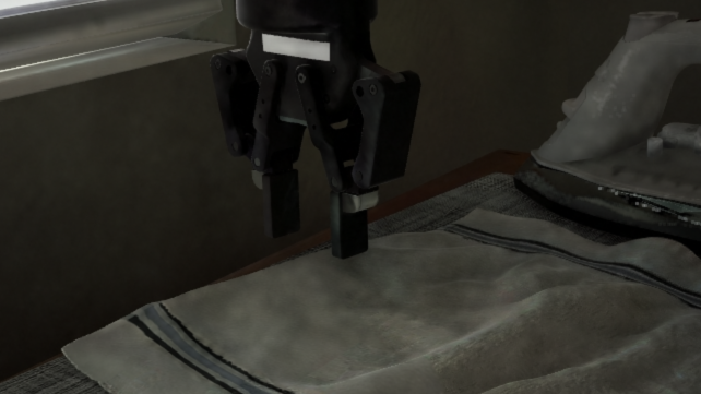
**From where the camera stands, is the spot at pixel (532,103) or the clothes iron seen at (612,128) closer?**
clothes iron seen at (612,128)

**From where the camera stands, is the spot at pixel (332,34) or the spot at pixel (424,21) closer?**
spot at pixel (332,34)

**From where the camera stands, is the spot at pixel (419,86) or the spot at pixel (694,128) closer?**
spot at pixel (419,86)

